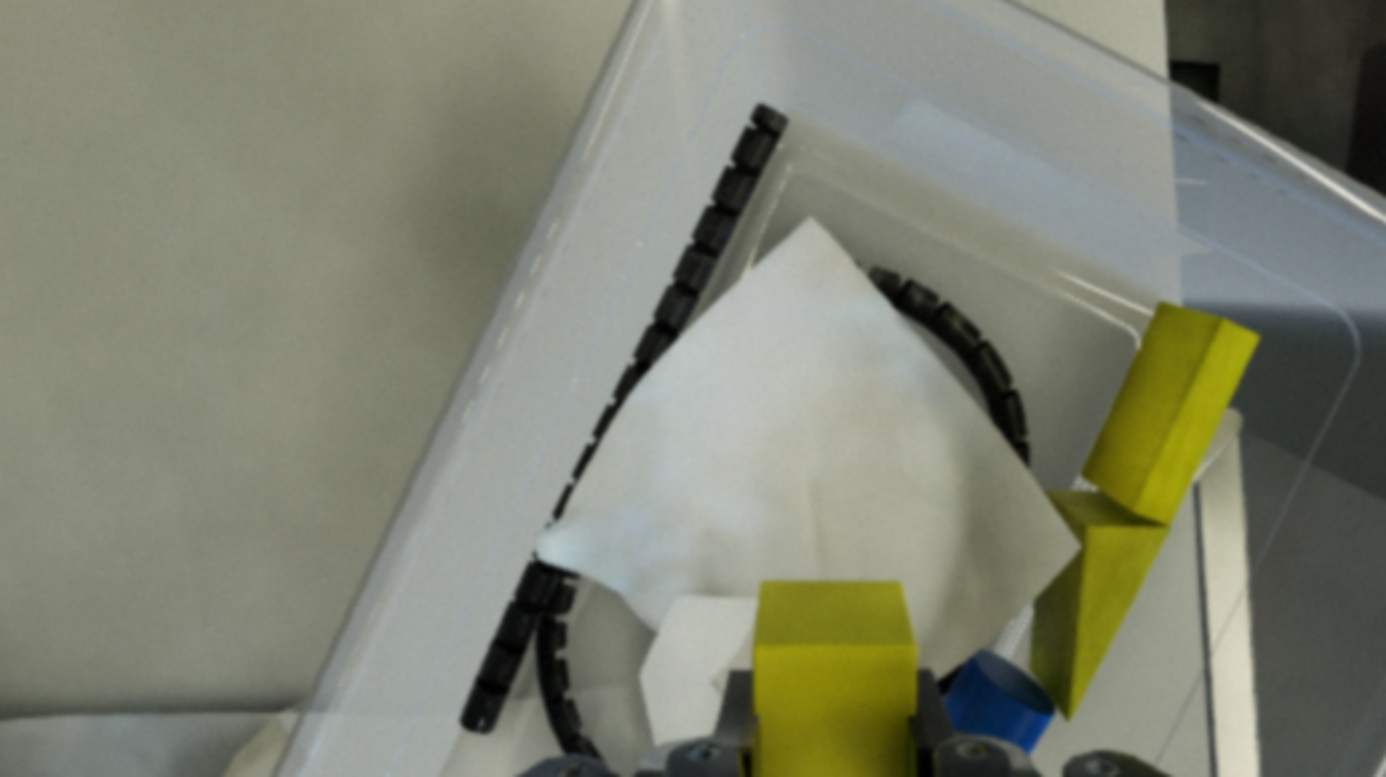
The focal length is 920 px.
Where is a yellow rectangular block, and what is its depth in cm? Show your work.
Position in the image: (1184, 420)
Edge pixels: (1123, 504), (1211, 315)
Apparent size = √((1211 − 1123)² + (504 − 315)²) = 208 px
True size ≈ 5.9 cm
Depth = focal length × true size / apparent size = 920 × 5.9 / 208 = 26.1 cm
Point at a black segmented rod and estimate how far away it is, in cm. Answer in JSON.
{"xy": [733, 196], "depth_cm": 26.4}
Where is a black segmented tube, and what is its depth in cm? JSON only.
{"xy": [925, 303], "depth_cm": 26.9}
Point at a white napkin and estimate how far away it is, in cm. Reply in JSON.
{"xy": [831, 487], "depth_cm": 28.0}
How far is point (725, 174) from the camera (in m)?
0.266
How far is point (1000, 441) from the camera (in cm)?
25.6
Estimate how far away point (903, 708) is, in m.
0.163
